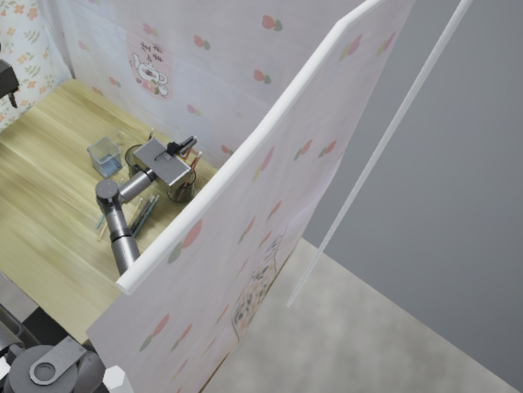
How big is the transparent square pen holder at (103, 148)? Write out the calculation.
True size ≈ 11.8 cm
Edge pixels: (96, 141), (116, 172)
Apparent size = √((116 − 96)² + (172 − 141)²) = 37 px
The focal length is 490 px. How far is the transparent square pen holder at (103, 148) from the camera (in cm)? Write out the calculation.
Depth = focal length × true size / apparent size = 490 × 11.8 / 37 = 156.3 cm
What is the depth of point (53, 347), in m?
0.732
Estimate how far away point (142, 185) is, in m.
1.315
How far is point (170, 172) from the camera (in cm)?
133.6
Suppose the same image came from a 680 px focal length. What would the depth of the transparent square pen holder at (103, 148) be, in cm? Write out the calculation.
Depth = focal length × true size / apparent size = 680 × 11.8 / 37 = 216.9 cm
